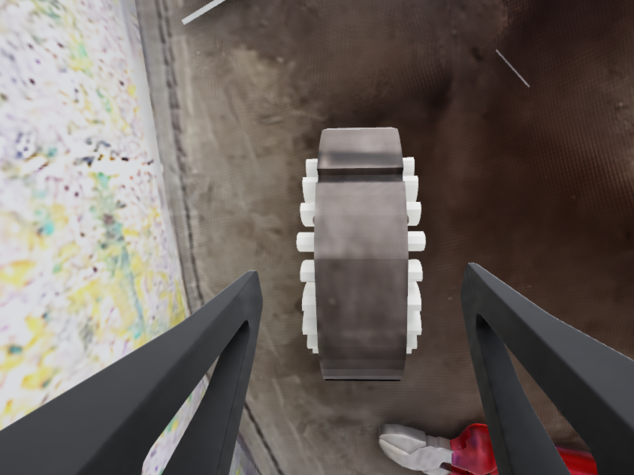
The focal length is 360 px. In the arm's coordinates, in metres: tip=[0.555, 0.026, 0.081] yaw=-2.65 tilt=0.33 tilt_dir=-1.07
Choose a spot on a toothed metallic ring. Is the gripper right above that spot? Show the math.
Toothed metallic ring: pixel (346, 205)
Spot straight below the gripper: (360, 269)
Error right in the image ≈ -0.003 m
Error up in the image ≈ 0.026 m
Image right, in the arm's axes = (cos(yaw), sin(yaw)) = (cos(-2.65), sin(-2.65)) = (-0.882, -0.472)
Image up, in the arm's axes = (-sin(yaw), cos(yaw)) = (0.472, -0.882)
Move = error right * image right + error up * image up = -0.003 * (-0.882, -0.472) + 0.026 * (0.472, -0.882) = (0.015, -0.022) m
New position = tip + move = (0.555, 0.026) + (0.015, -0.022) = (0.570, 0.004) m
Distance to move = sqrt(0.015^2 + (-0.022)^2) = 0.027 m
Lined up (within 0.02 m)? 0.027 >= 0.02, so no
